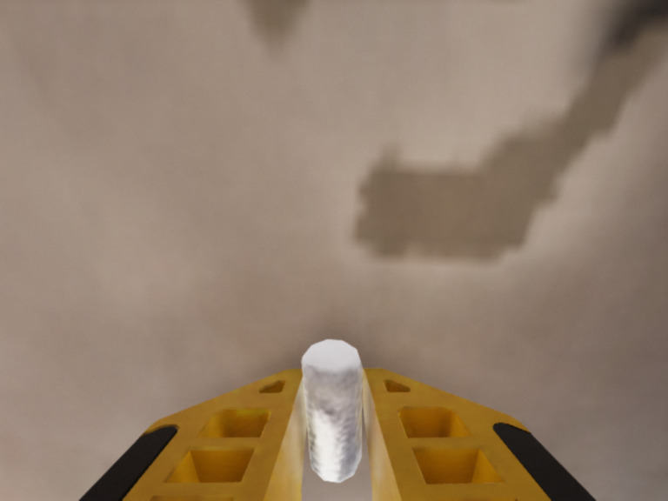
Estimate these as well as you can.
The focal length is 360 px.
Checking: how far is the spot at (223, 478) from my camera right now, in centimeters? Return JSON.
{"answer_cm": 6.3}
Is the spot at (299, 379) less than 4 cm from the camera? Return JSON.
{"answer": false}
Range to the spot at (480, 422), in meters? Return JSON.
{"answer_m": 0.066}
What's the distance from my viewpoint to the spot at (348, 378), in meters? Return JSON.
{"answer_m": 0.078}
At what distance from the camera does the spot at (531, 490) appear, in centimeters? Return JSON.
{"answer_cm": 4.9}
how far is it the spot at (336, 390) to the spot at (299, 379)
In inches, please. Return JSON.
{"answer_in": 0.5}
